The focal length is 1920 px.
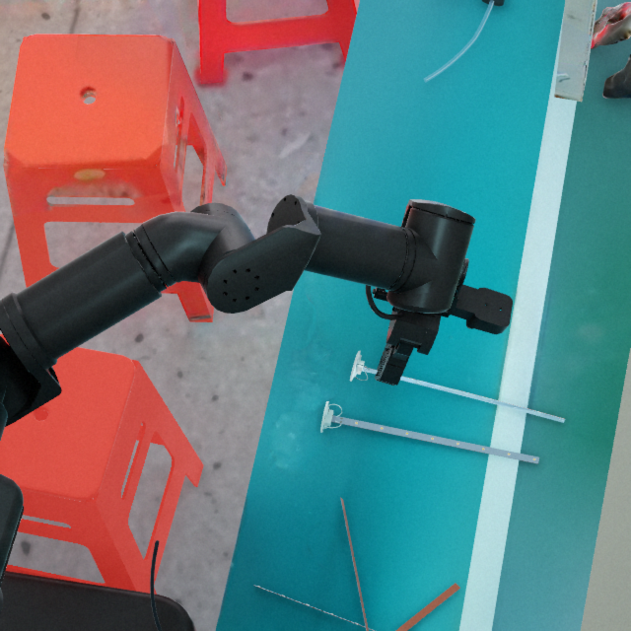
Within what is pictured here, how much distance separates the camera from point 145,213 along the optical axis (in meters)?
3.193

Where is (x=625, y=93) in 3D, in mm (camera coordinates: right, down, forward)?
(443, -318, 2744)

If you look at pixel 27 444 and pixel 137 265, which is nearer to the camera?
pixel 137 265

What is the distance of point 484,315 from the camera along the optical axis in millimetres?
2368

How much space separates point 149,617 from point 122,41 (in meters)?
0.966

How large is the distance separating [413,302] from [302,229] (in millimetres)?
201

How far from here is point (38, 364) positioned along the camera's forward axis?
2.090 meters

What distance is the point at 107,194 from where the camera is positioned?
315.5cm

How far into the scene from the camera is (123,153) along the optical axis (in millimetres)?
3090

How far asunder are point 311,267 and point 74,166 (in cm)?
103.3

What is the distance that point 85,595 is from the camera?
289.3cm

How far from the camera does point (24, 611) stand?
2.887 m

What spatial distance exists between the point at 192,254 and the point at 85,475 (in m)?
0.823

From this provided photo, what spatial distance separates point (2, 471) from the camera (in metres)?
2.834

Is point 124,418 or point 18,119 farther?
point 18,119

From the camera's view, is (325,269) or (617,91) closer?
(325,269)

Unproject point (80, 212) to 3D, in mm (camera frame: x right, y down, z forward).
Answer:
(-392, -172, 3203)

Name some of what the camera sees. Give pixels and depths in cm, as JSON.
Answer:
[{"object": "orange plastic stool", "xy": [134, 129], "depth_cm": 311.0}, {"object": "led strip", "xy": [540, 414], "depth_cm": 253.6}]
